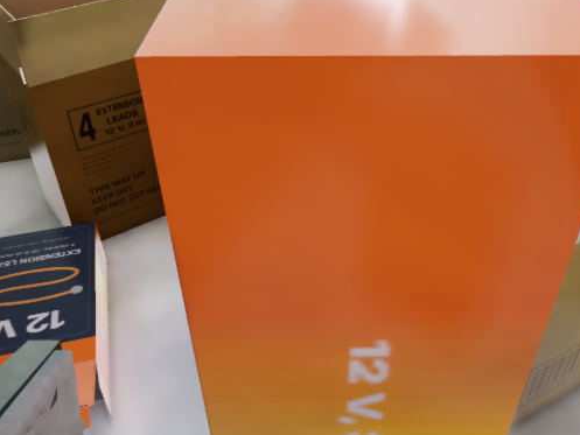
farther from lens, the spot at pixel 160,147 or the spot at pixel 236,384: The spot at pixel 236,384
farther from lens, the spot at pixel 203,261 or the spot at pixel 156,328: The spot at pixel 156,328
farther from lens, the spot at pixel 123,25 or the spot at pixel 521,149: The spot at pixel 123,25
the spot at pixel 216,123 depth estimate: 6.6 cm
